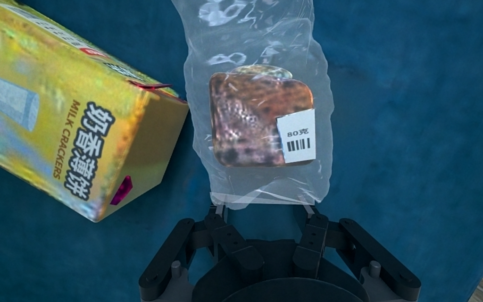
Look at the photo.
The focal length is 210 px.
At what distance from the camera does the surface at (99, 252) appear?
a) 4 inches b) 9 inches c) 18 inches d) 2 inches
b) 9 inches
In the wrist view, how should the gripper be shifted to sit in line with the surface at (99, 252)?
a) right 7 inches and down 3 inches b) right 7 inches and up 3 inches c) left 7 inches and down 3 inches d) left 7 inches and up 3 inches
c) left 7 inches and down 3 inches
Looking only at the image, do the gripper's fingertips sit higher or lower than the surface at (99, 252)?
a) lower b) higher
b) higher
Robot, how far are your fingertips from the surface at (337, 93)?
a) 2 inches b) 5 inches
b) 5 inches
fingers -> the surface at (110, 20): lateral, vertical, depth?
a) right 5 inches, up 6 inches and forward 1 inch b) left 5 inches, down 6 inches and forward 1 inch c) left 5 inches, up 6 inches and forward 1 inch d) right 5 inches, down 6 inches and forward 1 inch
c) left 5 inches, up 6 inches and forward 1 inch
